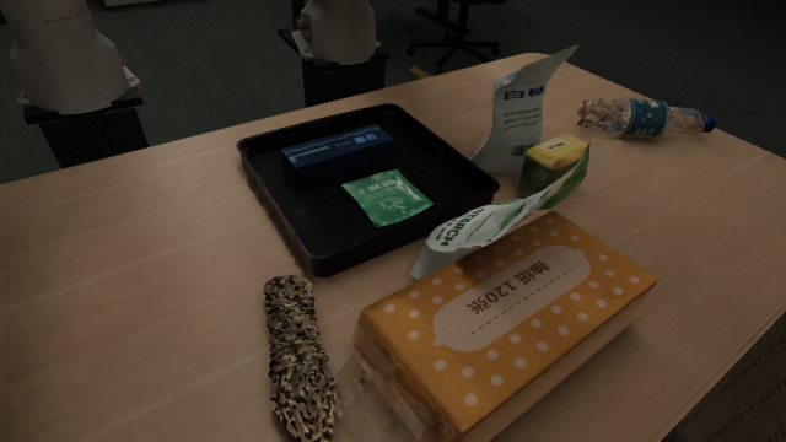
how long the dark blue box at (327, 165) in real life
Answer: Roughly 16.3cm
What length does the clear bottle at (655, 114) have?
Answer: Roughly 20.8cm
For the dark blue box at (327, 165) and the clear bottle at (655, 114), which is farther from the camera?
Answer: The clear bottle
